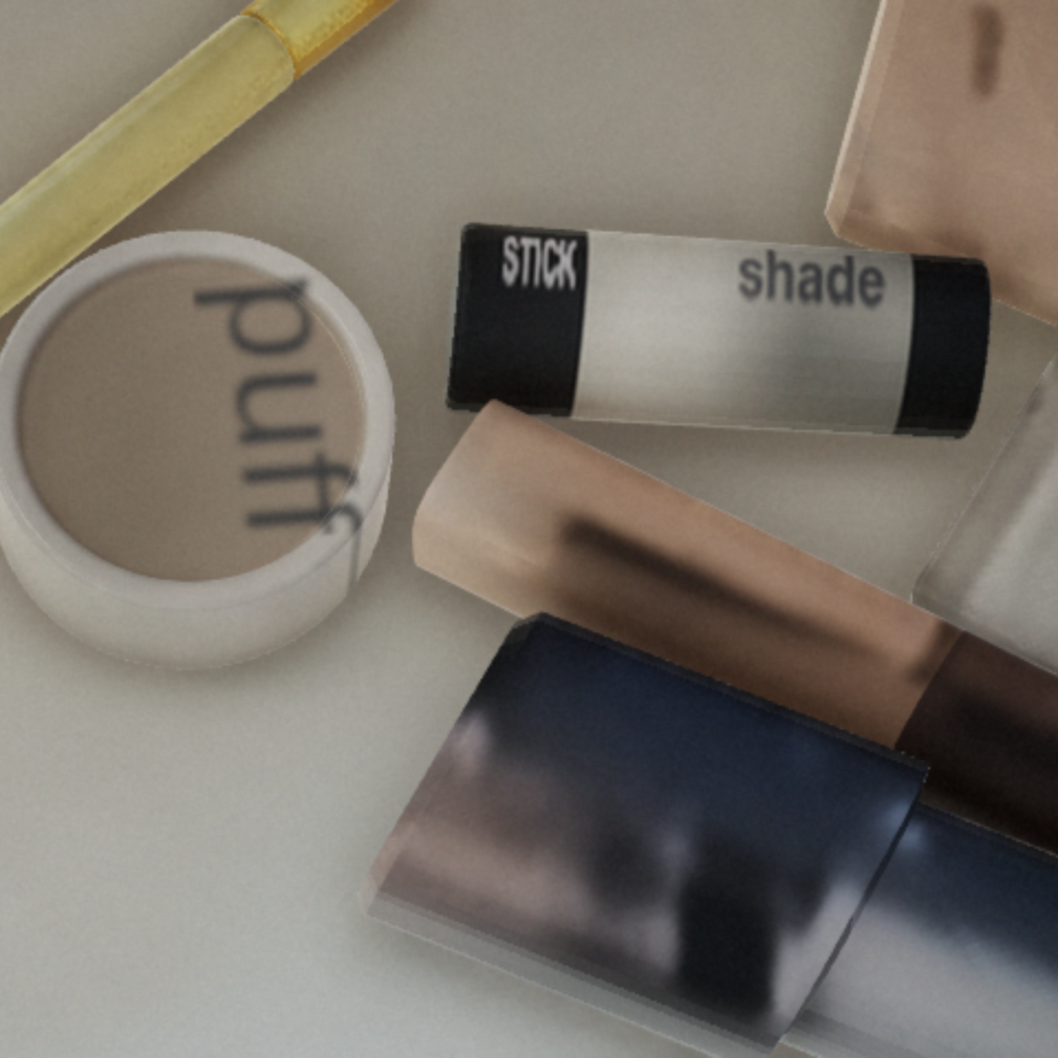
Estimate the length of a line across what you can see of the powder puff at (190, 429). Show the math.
Actual span ~ 5.1 cm
Opposite edges: (190, 231), (190, 667)
Apparent span = 667 - 231 = 436 px
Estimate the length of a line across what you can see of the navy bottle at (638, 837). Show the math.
Actual span ~ 4.9 cm
Opposite edges: (434, 757), (852, 922)
Apparent span = sqrt((852 - 434)**2 + (922 - 757)**2) = 449 px
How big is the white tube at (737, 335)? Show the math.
Actual span ~ 4.7 cm
Opposite edges: (582, 324), (987, 353)
Apparent span = sqrt((987 - 582)**2 + (353 - 324)**2) = 406 px
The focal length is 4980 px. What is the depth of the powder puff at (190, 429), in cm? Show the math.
Depth = focal length * actual span / apparent span = 4980 * 5.1 / 436 = 58.3 cm
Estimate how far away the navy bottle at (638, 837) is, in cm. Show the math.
Depth = focal length * actual span / apparent span = 4980 * 4.9 / 449 = 54.3 cm
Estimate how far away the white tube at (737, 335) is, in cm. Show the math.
Depth = focal length * actual span / apparent span = 4980 * 4.7 / 406 = 57.7 cm
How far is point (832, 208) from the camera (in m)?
0.595
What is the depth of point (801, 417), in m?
0.584
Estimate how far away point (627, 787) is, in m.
0.544
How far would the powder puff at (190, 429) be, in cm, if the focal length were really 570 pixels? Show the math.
Depth = focal length * actual span / apparent span = 570 * 5.1 / 436 = 6.7 cm
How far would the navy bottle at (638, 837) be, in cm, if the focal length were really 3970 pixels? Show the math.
Depth = focal length * actual span / apparent span = 3970 * 4.9 / 449 = 43.3 cm
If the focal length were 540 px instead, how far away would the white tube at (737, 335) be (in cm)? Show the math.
Depth = focal length * actual span / apparent span = 540 * 4.7 / 406 = 6.3 cm
